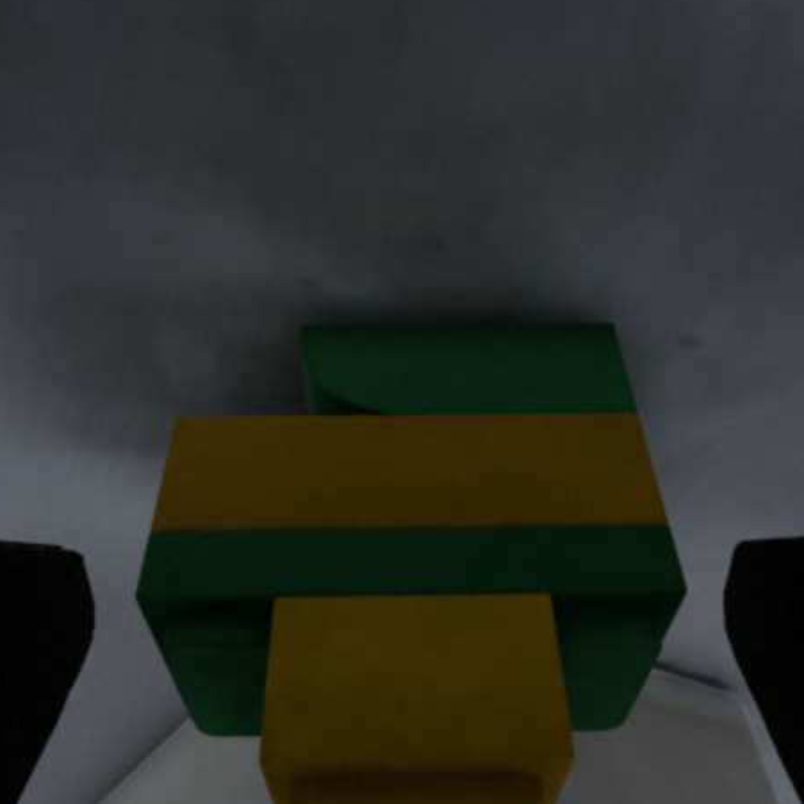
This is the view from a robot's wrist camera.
Q1. Please estimate the fingertips' distance from point (617, 309). A rough figure will do.
A1. Close to 0.05 meters.

Q2. Euclidean distance, fingertips → point (134, 535)? A rough figure will do.
A2. About 0.09 meters.

Q3. Say whether the toy brick at (221, 492) is left of the gripper. Answer yes or no.
A3. yes

